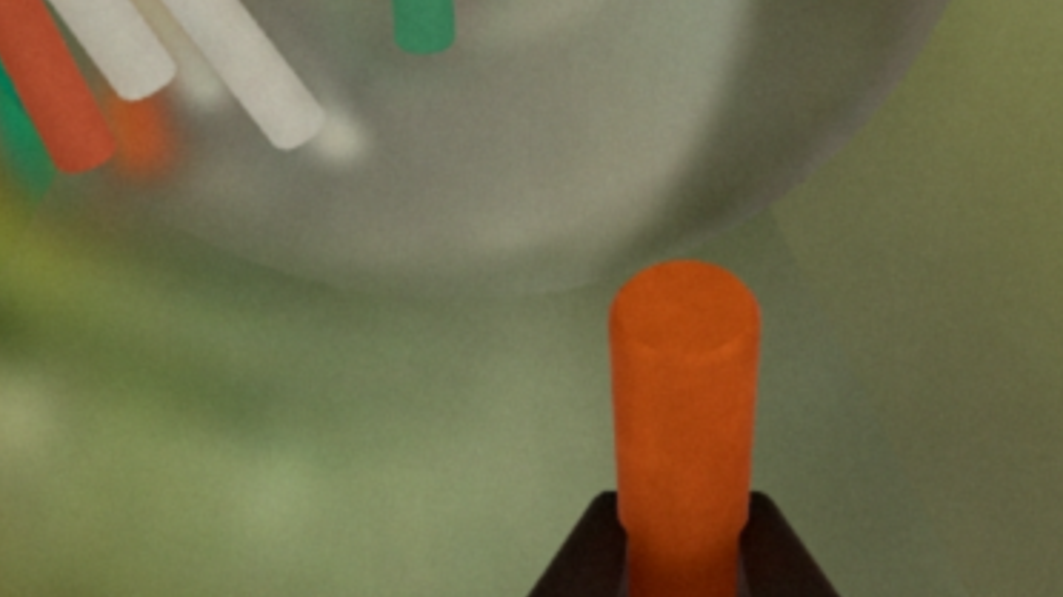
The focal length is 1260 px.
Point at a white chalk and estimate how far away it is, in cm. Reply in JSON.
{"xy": [278, 92], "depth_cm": 19.6}
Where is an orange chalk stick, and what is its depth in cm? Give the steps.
Position in the image: (672, 458)
Edges: (617, 465), (751, 465)
Span in pixels = 751 − 617 = 134 px
Physical span ≈ 1.0 cm
Distance from the camera = focal length × physical span ÷ span in pixels = 1260 × 1.0 ÷ 134 = 9.4 cm
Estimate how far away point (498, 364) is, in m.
0.216
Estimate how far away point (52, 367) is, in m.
0.172
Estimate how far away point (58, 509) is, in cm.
15.6
